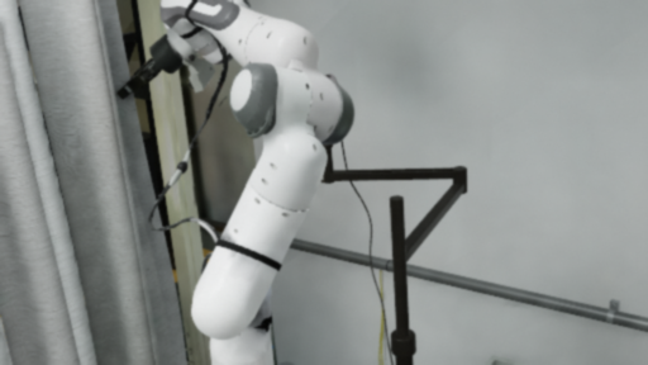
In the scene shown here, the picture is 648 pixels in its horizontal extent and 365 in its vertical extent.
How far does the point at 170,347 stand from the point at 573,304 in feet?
3.691

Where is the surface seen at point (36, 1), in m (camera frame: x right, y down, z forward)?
(-0.577, -0.361, 1.698)

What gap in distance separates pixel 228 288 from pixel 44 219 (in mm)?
521

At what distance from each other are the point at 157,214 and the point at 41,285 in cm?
36.9

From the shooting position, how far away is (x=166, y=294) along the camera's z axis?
81.43 inches

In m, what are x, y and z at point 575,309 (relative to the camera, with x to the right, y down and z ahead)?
(0.707, 0.358, 2.383)

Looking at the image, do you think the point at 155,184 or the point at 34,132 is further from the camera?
the point at 155,184

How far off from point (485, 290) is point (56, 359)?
51.65 inches

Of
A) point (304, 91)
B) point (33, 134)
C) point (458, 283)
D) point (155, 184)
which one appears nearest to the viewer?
point (304, 91)

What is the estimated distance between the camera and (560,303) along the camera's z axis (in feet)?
7.912

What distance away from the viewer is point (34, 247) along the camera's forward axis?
65.69 inches

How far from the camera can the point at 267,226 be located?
1.360 meters

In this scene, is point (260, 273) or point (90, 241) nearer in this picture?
point (260, 273)

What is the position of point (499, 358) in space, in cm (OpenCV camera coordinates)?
(53.7, 53.7, 259.5)

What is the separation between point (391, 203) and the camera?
1.514 m

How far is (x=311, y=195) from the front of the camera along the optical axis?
136.6 cm

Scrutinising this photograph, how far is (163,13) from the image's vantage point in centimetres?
164.9

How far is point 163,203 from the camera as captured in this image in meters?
2.994

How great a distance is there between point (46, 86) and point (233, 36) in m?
0.485

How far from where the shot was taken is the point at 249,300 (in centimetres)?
136.6

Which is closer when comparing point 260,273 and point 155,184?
point 260,273

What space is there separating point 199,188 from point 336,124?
208.0 centimetres

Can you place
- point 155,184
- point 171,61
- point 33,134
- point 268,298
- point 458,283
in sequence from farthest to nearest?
point 155,184
point 458,283
point 171,61
point 33,134
point 268,298
